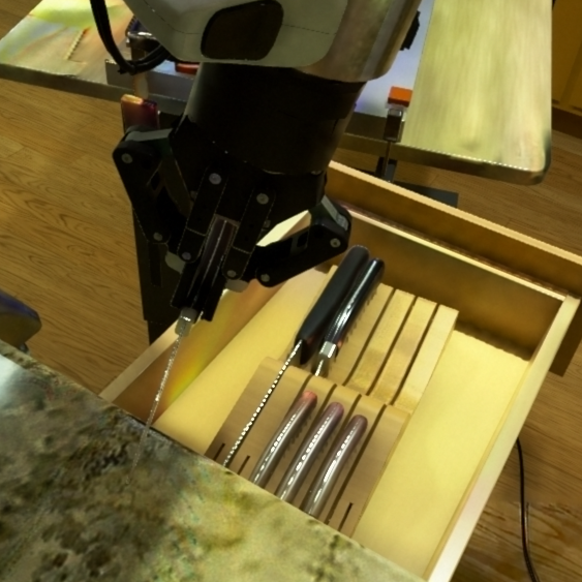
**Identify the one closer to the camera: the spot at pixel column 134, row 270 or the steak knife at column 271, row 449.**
steak knife at column 271, row 449

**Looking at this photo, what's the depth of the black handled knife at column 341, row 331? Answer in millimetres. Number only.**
647

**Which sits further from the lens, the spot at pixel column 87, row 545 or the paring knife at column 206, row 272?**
paring knife at column 206, row 272

